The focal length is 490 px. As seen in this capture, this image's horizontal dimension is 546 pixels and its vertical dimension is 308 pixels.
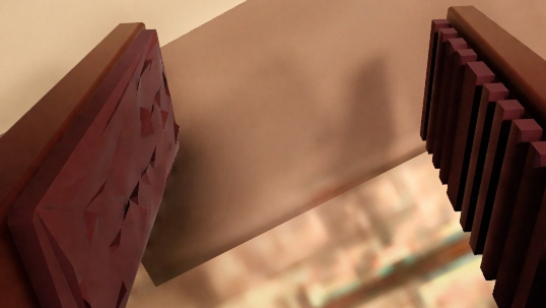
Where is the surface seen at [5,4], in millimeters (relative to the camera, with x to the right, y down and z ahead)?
(-58, -33, 108)

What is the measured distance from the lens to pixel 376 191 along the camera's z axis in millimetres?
110

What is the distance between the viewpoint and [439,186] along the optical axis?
10.9 cm

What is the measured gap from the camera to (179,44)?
0.107m

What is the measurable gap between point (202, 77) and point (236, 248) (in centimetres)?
4.0

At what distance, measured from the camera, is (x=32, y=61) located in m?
0.110

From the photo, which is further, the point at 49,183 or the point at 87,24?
the point at 87,24

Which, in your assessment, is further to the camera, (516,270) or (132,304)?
(132,304)

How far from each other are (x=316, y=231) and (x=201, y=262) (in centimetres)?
2.8

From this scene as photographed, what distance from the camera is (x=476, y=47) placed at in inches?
2.42

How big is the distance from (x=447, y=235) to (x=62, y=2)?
0.327 feet

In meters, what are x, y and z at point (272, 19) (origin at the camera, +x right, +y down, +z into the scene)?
(0.000, -0.029, 0.105)

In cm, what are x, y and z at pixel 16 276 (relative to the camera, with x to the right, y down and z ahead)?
(-2.0, 1.0, 3.9)

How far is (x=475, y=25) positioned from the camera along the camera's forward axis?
64 mm

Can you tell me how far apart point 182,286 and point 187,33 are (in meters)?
0.058

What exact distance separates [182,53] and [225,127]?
0.019 metres

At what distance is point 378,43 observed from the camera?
0.343 ft

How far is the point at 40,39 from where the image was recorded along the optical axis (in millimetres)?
109

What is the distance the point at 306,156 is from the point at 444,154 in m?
0.045

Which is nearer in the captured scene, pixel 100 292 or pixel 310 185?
pixel 100 292

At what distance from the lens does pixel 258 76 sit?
0.107 m
